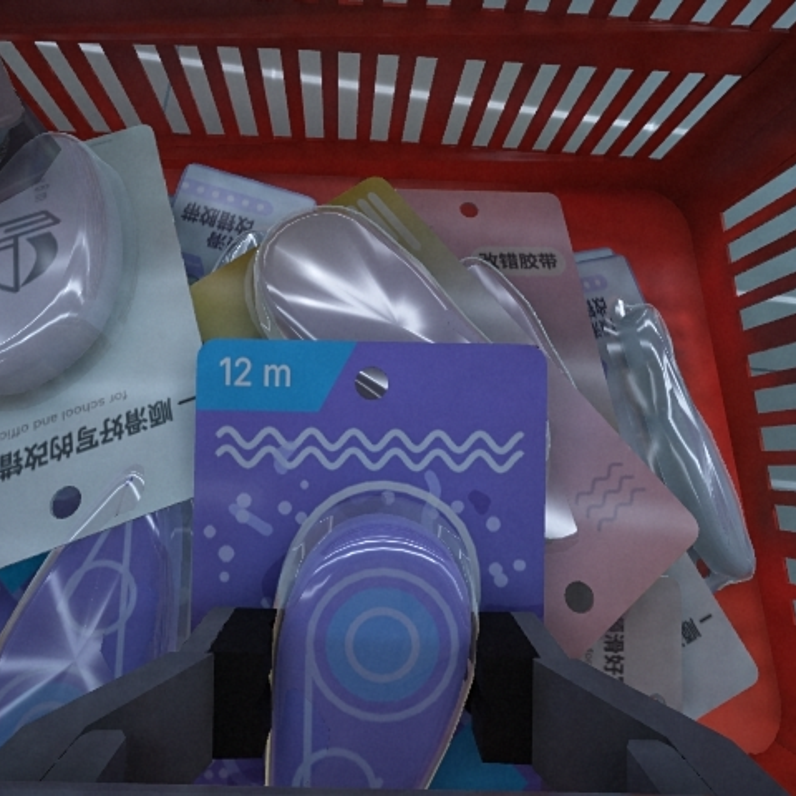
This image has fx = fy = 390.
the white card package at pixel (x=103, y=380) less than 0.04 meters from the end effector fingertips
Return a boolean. false
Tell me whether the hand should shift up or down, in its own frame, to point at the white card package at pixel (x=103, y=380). up
